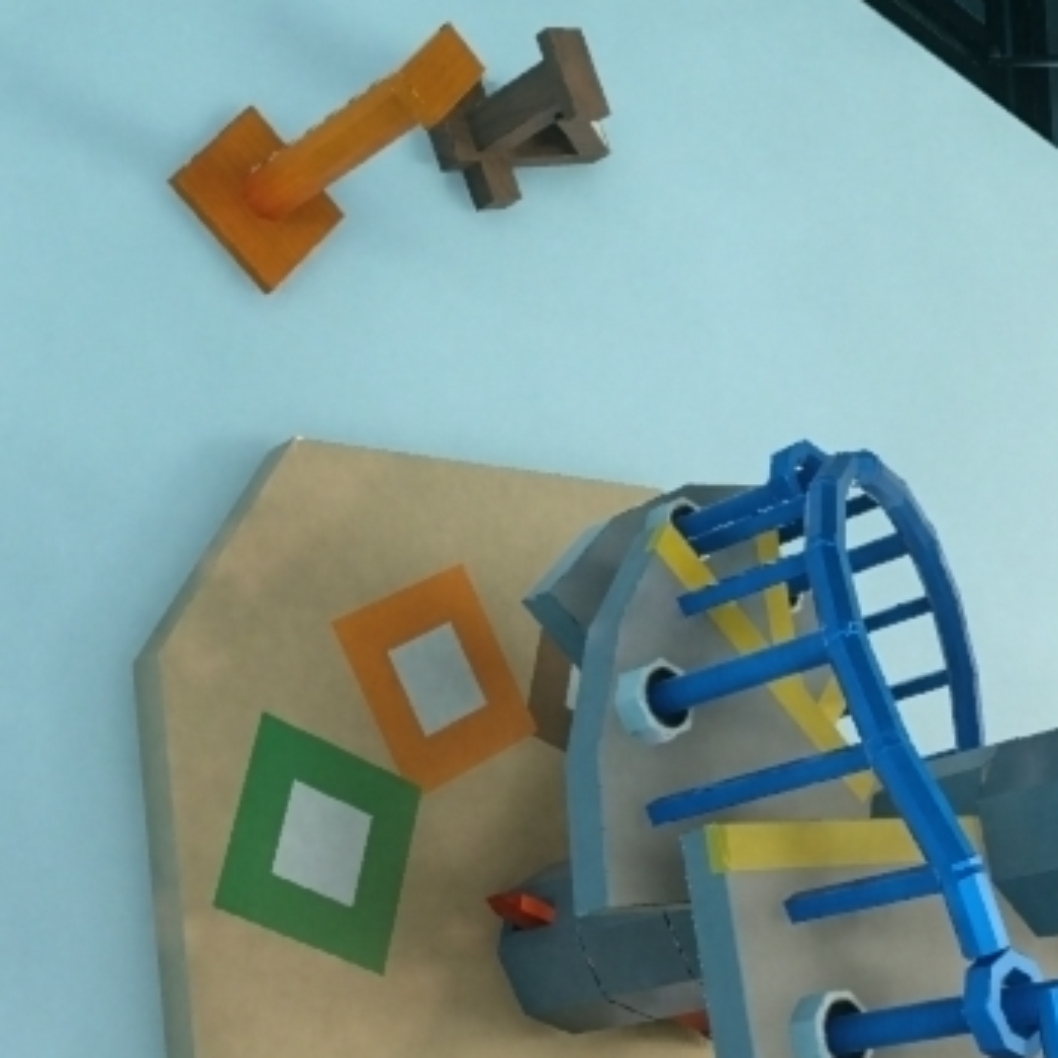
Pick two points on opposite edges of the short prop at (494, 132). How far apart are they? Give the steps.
Real size ≈ 5.1 cm
Edge pixels: (436, 162), (599, 80)
Size in the image = √((599 − 436)² + (162 − 80)²) = 182 px
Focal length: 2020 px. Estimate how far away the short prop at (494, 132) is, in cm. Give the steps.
Depth = focal length × real size ÷ size in the image = 2020 × 5.1 ÷ 182 = 56.6 cm
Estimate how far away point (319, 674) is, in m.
0.46
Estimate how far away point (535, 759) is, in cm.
50.0
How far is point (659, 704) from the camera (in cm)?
36.3
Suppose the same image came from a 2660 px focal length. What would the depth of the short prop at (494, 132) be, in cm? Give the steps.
Depth = focal length × real size ÷ size in the image = 2660 × 5.1 ÷ 182 = 74.5 cm
